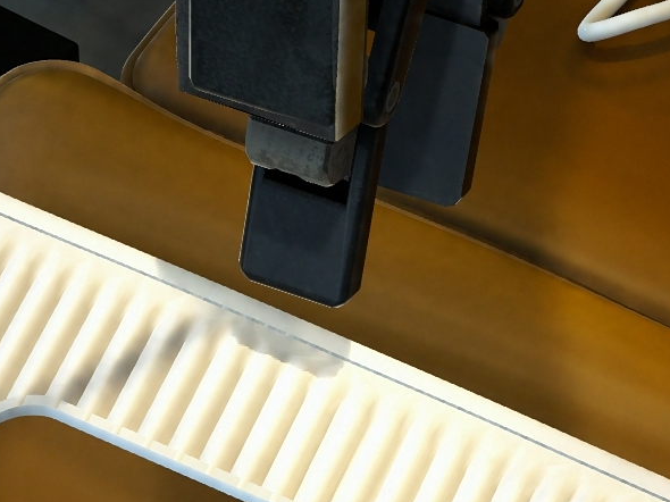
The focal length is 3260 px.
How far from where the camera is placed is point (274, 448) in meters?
0.604

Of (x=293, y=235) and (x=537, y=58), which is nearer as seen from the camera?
(x=293, y=235)

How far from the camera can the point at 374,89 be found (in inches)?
21.95

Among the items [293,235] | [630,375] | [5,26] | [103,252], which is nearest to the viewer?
[293,235]

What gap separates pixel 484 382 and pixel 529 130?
9.9 centimetres

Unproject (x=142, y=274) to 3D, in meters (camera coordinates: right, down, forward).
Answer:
(-0.037, 0.004, 0.620)

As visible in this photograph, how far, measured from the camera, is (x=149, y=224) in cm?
104.0

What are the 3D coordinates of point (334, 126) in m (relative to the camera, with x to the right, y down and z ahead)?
(0.000, -0.021, 0.541)

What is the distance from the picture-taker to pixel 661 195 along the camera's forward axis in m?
1.066

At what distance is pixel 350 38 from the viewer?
531 millimetres

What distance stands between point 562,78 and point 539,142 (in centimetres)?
3.5

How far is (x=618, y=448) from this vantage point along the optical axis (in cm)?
101.4

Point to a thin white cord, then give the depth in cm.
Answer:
(595, 25), 108.6 cm

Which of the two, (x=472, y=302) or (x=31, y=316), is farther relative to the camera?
(x=472, y=302)

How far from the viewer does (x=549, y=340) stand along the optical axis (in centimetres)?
102.5

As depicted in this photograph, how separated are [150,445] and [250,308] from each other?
3.5 centimetres

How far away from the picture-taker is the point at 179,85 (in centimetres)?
55.2

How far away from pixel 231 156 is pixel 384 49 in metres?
0.498
